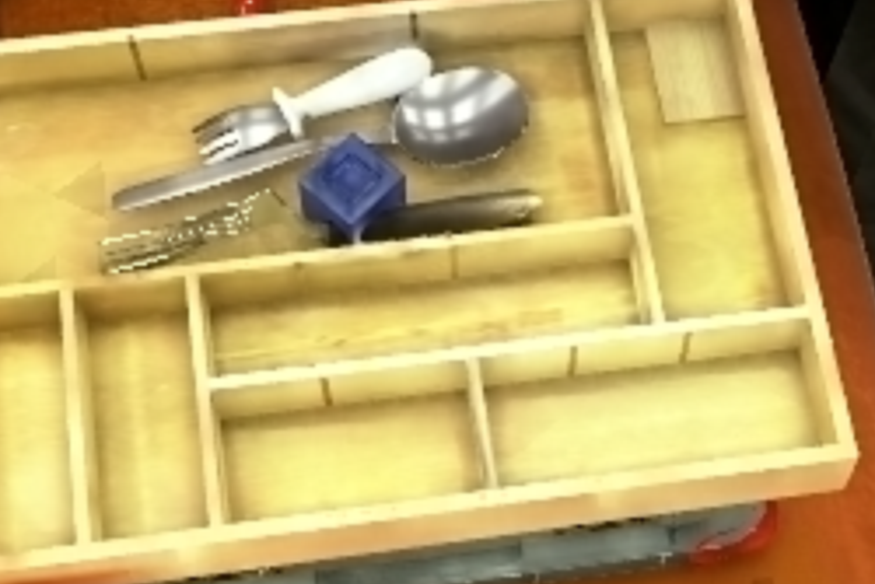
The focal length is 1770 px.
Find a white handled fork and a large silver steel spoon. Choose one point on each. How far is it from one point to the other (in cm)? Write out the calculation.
White handled fork: at (369, 82), depth ≈ 96.6 cm
Large silver steel spoon: at (467, 106), depth ≈ 97.5 cm
Gap in the image plane ≈ 5.4 cm
Depth gap = 97.5 − 96.6 = 0.9 cm
Distance = √(gap in the image plane² + depth gap²) = √(5.4² + 0.9²) = 5.5 cm
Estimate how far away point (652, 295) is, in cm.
90.7
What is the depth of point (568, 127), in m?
0.980
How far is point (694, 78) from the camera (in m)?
0.991
